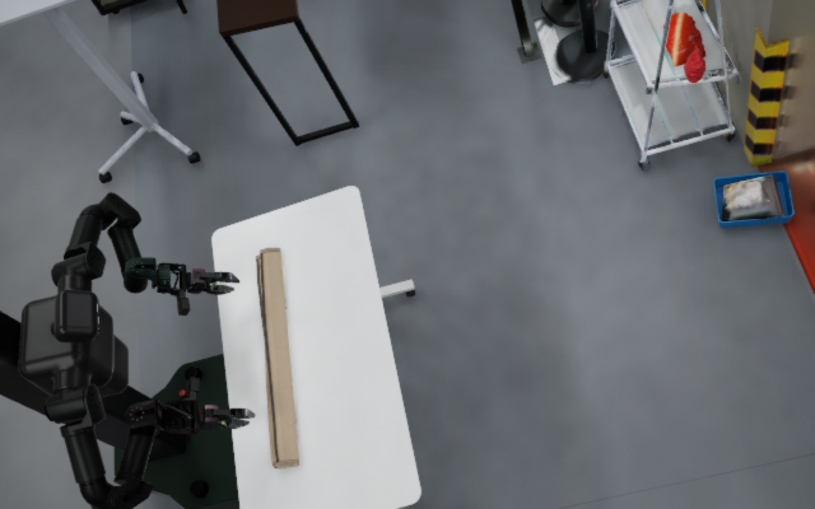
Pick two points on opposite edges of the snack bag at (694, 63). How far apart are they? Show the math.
Actual size ≈ 12.5 cm
Edges: (694, 49), (694, 82)
Apparent size = 82 - 49 = 33 px
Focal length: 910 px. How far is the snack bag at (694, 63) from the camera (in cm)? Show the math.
Distance from the camera = focal length * actual size / apparent size = 910 * 12.5 / 33 = 344.7 cm
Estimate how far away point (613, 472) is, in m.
3.44
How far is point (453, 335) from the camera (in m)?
3.86
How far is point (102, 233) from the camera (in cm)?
461.6
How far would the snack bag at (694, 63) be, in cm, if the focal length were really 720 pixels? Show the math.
Distance from the camera = focal length * actual size / apparent size = 720 * 12.5 / 33 = 272.7 cm
